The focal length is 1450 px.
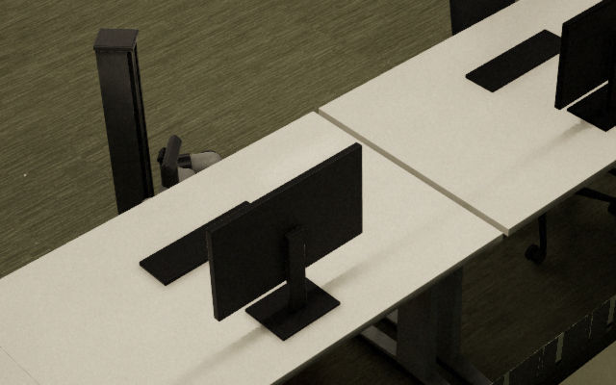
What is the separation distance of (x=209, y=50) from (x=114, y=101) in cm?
209.0

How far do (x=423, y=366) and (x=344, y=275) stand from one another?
2.683ft

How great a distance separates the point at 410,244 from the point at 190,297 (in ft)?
2.246

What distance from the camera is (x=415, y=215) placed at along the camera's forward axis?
14.703 feet

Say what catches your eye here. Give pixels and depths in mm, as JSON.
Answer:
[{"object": "monitor", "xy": [300, 236], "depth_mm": 3985}]

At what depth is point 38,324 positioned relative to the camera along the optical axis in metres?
4.147

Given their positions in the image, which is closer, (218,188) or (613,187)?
(218,188)

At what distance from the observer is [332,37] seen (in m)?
6.800

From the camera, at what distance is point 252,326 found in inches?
162.11

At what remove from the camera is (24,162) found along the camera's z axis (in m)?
6.113

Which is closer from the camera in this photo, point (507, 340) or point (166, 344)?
point (166, 344)

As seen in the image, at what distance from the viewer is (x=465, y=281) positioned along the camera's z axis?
5465 millimetres

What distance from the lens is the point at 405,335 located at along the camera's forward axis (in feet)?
16.282

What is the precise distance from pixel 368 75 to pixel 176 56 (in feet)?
2.944

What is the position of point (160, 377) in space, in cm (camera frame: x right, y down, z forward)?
(-40.3, 50.6, 397.2)

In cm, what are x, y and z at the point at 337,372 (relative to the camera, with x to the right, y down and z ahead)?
(10.3, 63.1, 511.7)

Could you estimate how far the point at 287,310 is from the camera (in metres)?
4.149

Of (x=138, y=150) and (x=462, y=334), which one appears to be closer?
(x=138, y=150)
